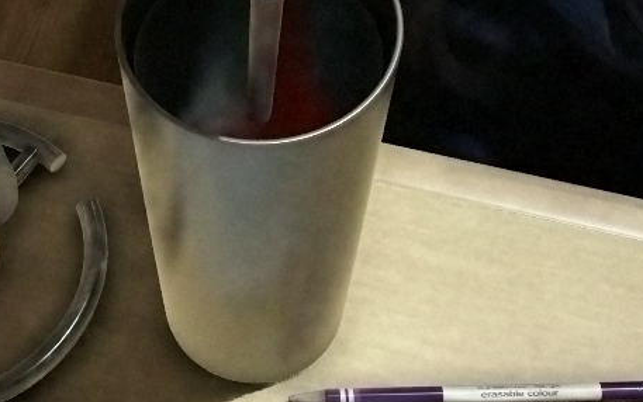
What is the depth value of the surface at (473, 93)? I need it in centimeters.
56.6 centimetres

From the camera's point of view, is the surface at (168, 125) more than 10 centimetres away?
Yes

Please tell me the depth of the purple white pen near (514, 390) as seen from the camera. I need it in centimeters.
50.5 centimetres

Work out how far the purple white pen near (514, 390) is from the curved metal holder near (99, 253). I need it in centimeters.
17.1 centimetres

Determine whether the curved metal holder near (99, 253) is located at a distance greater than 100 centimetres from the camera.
No

